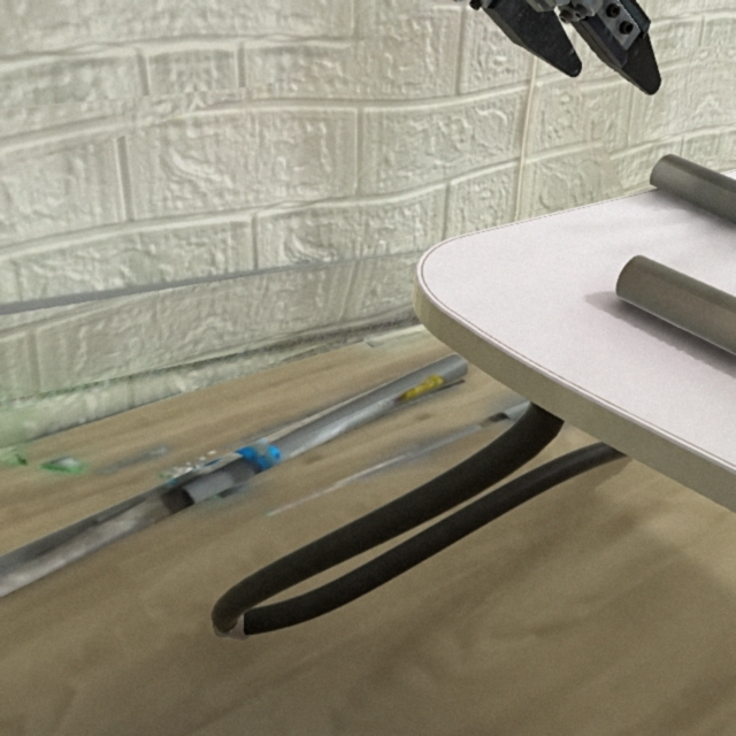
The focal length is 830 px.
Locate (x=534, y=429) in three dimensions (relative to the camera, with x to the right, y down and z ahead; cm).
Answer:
(6.4, 2.4, 32.0)

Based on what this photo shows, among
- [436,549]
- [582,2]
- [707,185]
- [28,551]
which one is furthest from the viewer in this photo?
[28,551]

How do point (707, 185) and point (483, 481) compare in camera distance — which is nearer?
point (483, 481)

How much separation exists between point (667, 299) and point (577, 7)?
0.113m

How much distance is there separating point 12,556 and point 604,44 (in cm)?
43.5

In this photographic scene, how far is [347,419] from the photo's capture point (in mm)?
666

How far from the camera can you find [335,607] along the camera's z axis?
47.4 centimetres

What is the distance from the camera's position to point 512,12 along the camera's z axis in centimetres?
37.5

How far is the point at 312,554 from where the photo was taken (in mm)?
399

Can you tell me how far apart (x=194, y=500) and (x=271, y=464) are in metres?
0.068

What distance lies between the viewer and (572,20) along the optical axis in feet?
1.060

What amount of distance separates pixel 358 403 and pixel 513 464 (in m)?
0.352

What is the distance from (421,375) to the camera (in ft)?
2.369

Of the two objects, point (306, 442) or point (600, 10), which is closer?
point (600, 10)

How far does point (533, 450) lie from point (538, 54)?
7.57 inches

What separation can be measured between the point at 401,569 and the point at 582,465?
135mm

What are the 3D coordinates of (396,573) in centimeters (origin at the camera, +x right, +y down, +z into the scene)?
(1.6, 11.7, 47.3)

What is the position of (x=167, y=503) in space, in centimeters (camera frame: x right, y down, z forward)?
(-13.7, 9.3, 56.6)

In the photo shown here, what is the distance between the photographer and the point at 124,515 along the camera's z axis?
548mm

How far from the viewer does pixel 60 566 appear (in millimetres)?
522

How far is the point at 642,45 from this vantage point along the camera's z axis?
0.341 meters

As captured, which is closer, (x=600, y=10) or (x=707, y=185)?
(x=600, y=10)

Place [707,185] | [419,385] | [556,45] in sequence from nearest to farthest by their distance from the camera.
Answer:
[556,45] → [707,185] → [419,385]
